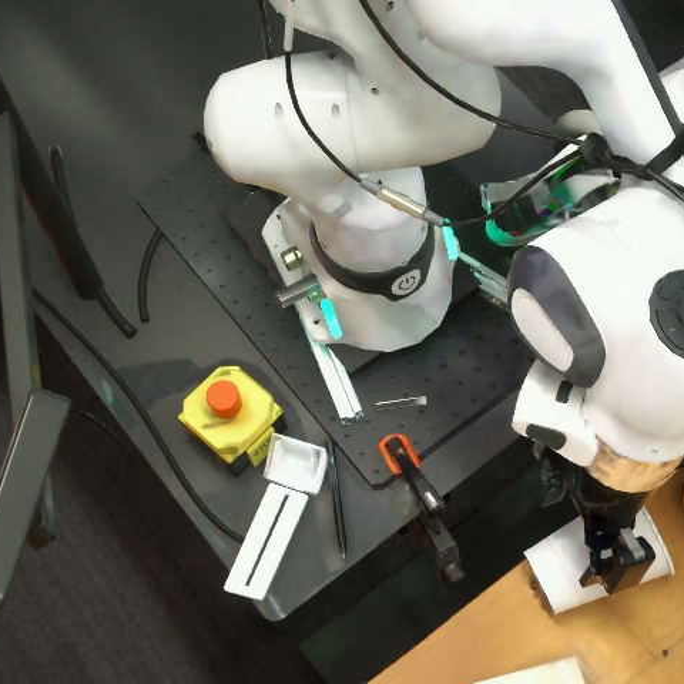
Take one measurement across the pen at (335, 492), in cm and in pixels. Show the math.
Real size ~ 12.8 cm
Endpoints: (328, 440), (344, 559)
Size in the image = sqrt((344 - 328)**2 + (559 - 440)**2) = 120 px
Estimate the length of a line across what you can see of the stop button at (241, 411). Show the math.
Real size ~ 9.0 cm
Endpoints: (203, 449), (264, 389)
Size in the image = sqrt((264 - 203)**2 + (449 - 389)**2) = 86 px
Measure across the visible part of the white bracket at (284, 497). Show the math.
Real size ~ 16.4 cm
Endpoints: (253, 598), (302, 441)
Size in the image = sqrt((302 - 253)**2 + (598 - 441)**2) = 164 px
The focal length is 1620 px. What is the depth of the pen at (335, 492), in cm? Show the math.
Distance = focal length * real size / size in the image = 1620 * 12.8 / 120 = 172.8 cm
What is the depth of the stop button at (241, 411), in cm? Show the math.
Distance = focal length * real size / size in the image = 1620 * 9.0 / 86 = 169.5 cm
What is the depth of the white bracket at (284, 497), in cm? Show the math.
Distance = focal length * real size / size in the image = 1620 * 16.4 / 164 = 162.0 cm
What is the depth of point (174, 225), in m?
1.79
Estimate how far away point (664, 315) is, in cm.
107.6
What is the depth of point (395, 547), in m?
2.38
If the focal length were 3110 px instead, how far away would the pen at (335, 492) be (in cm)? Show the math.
Distance = focal length * real size / size in the image = 3110 * 12.8 / 120 = 331.7 cm
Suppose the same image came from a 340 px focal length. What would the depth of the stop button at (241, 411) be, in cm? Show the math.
Distance = focal length * real size / size in the image = 340 * 9.0 / 86 = 35.6 cm
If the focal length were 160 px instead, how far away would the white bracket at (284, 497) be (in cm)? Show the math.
Distance = focal length * real size / size in the image = 160 * 16.4 / 164 = 16.0 cm
